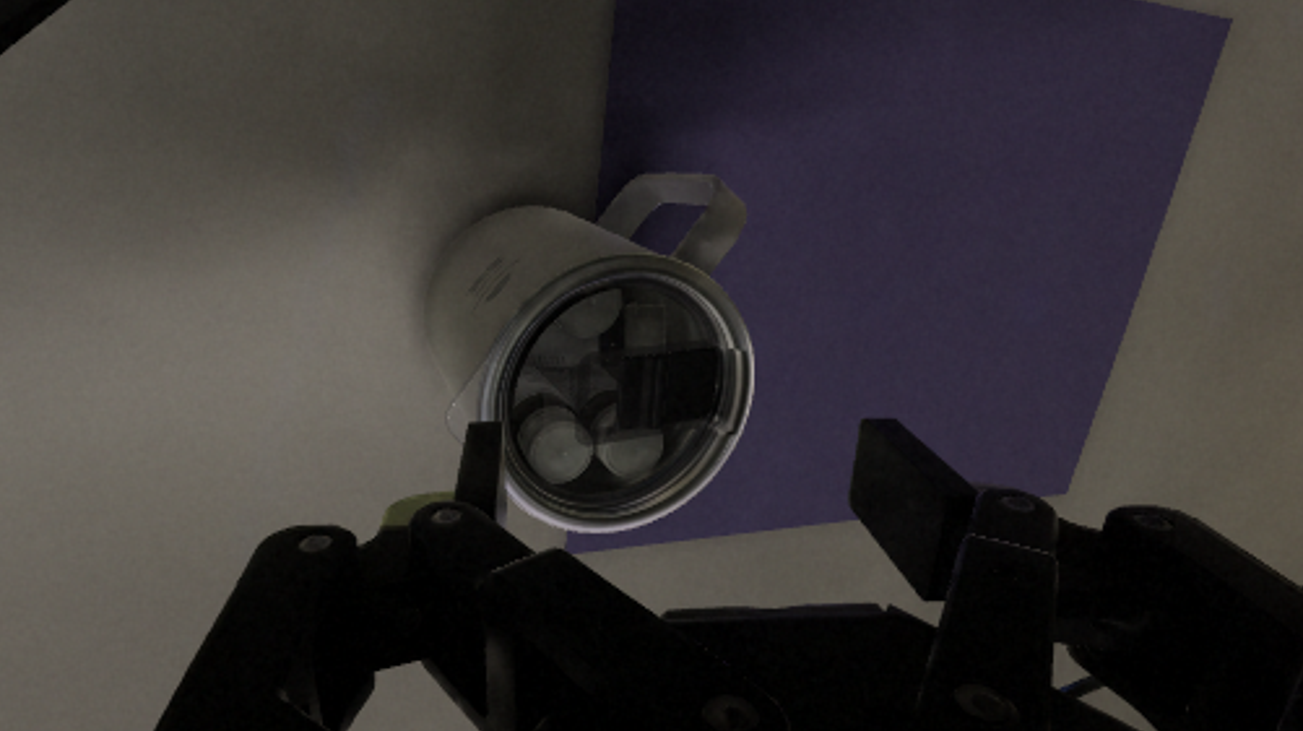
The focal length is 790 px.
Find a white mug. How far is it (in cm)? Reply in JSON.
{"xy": [479, 308], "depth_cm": 23.1}
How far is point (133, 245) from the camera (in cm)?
25.7
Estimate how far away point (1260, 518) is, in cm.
58.9
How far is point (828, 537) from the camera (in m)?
0.428
